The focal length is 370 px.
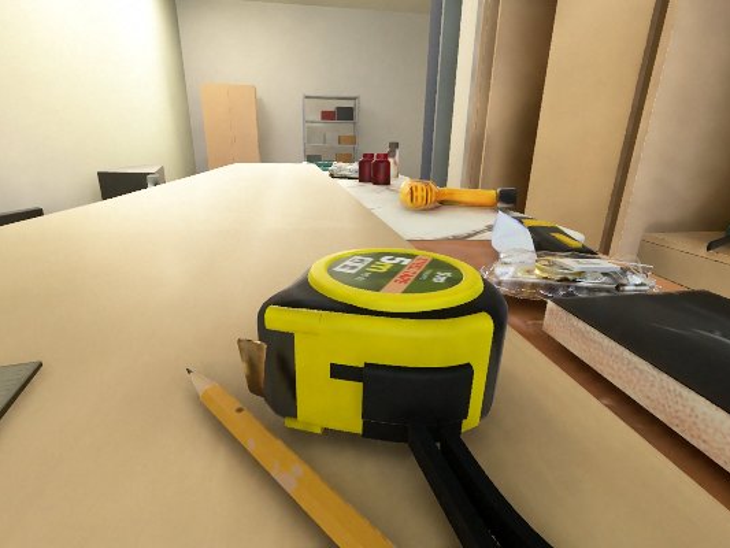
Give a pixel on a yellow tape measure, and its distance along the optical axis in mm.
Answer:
(367, 359), 91 mm

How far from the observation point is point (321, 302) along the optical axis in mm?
96

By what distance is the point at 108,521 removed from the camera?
80mm

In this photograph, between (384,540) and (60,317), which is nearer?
(384,540)

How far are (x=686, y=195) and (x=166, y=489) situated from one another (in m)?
1.318

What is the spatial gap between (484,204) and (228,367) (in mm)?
629

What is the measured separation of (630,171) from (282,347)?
1189 mm

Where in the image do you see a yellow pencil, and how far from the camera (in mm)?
[285,471], 87 mm

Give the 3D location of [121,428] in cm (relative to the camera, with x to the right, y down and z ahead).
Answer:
(-7.3, 4.6, 10.6)

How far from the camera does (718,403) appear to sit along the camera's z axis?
0.128 meters

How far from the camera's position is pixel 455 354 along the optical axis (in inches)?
3.56

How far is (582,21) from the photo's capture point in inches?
45.40

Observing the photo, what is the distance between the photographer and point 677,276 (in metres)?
0.937

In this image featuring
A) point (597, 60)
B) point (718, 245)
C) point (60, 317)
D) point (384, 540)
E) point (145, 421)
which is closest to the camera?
point (384, 540)

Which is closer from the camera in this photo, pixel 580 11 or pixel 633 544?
pixel 633 544

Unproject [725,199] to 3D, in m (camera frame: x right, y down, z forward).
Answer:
(0.968, -0.201, 1.039)

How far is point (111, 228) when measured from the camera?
366mm

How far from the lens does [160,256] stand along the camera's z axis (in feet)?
0.895

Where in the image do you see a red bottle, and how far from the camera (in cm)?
(378,169), 106.2 cm

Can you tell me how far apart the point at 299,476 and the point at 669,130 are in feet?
4.010

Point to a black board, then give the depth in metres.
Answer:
(715,396), 0.132 metres
